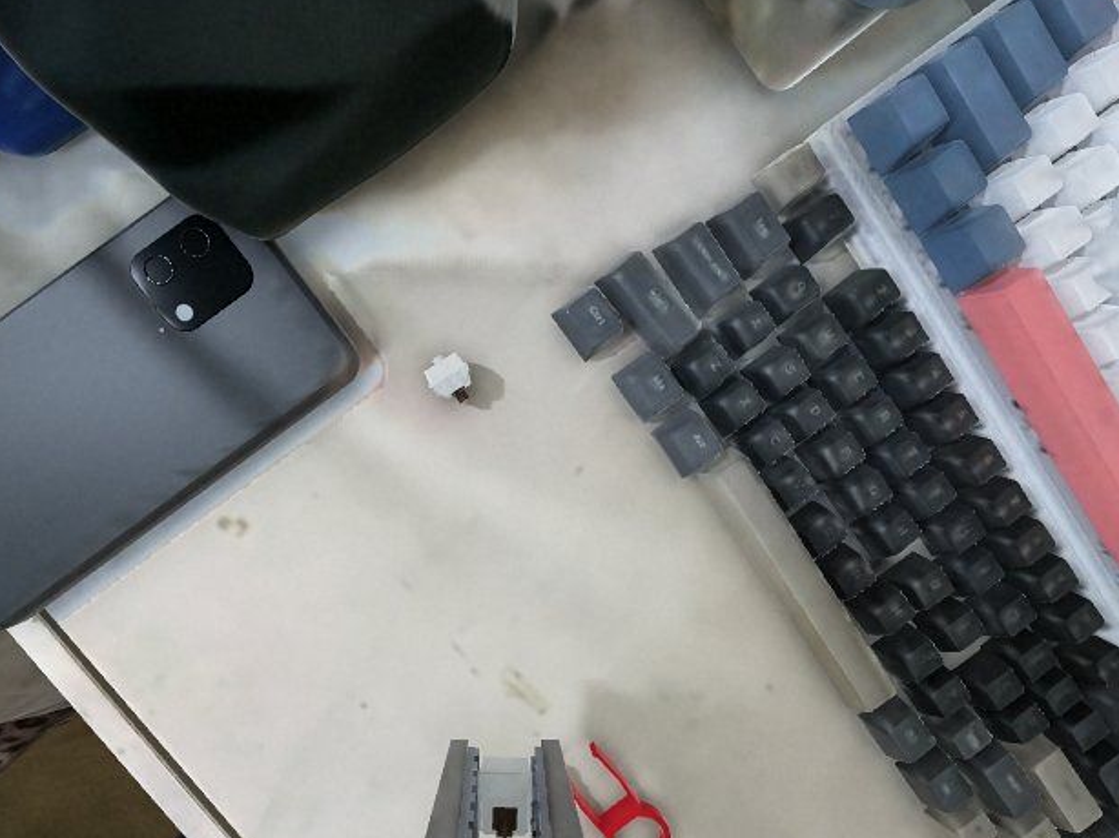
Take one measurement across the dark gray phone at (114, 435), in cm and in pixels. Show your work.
Real size ≈ 8.5 cm
Edges: (18, 304), (171, 513)
Size in the image = √((171 - 18)² + (513 - 304)²) = 259 px
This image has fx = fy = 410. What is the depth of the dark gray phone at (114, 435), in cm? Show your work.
Distance = focal length · real size / size in the image = 410 · 8.5 / 259 = 13.5 cm
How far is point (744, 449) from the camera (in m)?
0.157
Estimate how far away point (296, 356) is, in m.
0.142
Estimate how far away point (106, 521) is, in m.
0.141
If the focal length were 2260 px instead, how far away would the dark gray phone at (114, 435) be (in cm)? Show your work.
Distance = focal length · real size / size in the image = 2260 · 8.5 / 259 = 74.2 cm
